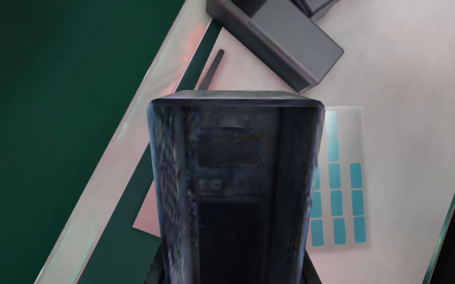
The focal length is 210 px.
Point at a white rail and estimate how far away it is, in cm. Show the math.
Position in the image: (158, 79)
Opposite edges: (112, 137), (142, 154)
Size in pixels = sqrt((142 - 112)**2 + (154 - 137)**2) = 34 px
Physical size ~ 4.0 cm
Distance = focal length * physical size / size in pixels = 210 * 4.0 / 34 = 24.7 cm
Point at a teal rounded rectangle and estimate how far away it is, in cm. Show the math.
Position in the image: (357, 230)
Opposite edges: (358, 216), (360, 242)
Size in pixels = sqrt((360 - 358)**2 + (242 - 216)**2) = 26 px
Physical size ~ 3.2 cm
Distance = focal length * physical size / size in pixels = 210 * 3.2 / 26 = 25.8 cm
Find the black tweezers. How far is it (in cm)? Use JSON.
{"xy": [207, 83], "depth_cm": 25.4}
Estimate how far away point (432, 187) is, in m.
0.294
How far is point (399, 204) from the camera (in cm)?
28.6
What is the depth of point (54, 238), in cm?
24.3
